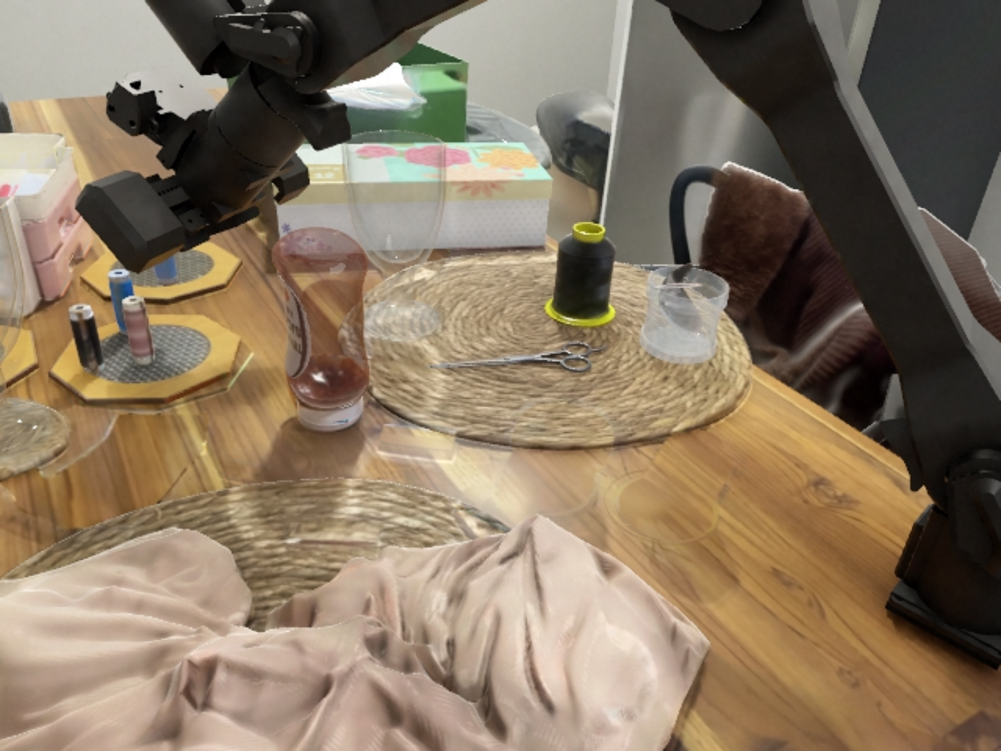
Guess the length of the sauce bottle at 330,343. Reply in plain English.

124 mm, roughly.

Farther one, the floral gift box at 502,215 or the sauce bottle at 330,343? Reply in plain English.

The floral gift box sits farther back.

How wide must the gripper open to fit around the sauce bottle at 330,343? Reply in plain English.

About 53 mm.

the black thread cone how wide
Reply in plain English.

50 mm or so.

